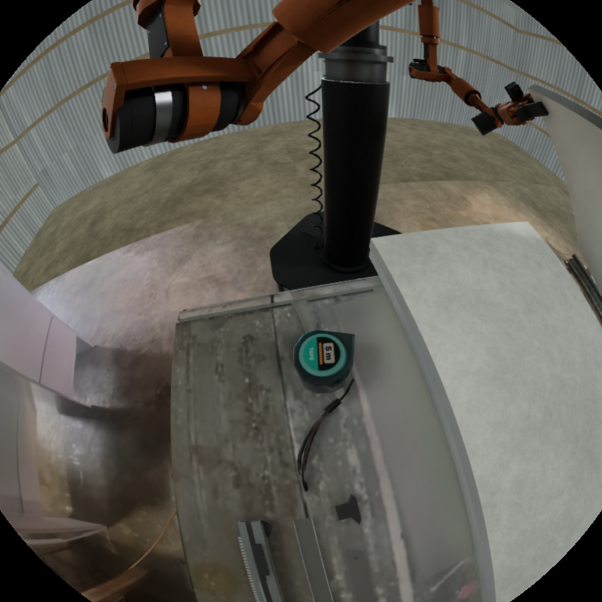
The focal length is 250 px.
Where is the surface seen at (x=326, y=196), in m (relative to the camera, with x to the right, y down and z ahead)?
(0.071, -0.290, 0.658)

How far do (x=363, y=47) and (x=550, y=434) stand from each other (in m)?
0.682

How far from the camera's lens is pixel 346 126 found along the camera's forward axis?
45.0 centimetres

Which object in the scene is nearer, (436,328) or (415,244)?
(436,328)

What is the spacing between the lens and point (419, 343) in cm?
26.7

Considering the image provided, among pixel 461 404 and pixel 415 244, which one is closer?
pixel 461 404

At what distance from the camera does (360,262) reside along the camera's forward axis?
82.6cm

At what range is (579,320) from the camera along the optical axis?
0.773 feet

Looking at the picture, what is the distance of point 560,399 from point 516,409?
0.091m

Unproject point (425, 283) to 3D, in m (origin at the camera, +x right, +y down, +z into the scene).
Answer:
(0.160, -0.023, 0.298)

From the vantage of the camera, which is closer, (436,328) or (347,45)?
(436,328)

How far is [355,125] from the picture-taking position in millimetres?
441

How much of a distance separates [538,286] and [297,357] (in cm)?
39.6

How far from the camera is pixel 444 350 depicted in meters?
0.245

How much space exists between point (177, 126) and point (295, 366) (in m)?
0.243

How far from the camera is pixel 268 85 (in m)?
0.157

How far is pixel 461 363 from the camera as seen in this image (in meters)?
0.235

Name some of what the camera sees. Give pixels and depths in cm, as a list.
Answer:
- grey metal blade channel [305,540]: 17.4 cm
- dark knife end cap [350,506]: 18.7 cm
- board [455,451]: 20.2 cm
